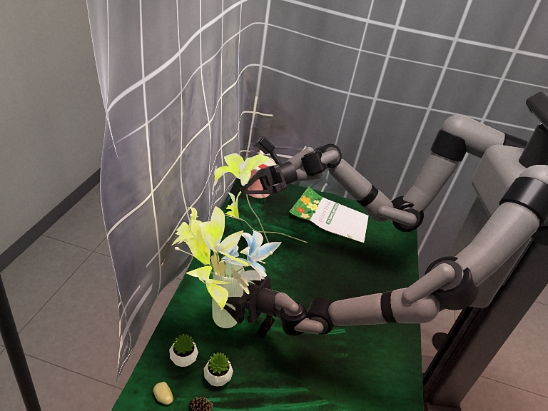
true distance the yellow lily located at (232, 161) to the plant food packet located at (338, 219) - 0.5 m
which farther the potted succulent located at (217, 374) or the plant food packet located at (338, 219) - the plant food packet
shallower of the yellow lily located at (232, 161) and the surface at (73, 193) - the yellow lily located at (232, 161)
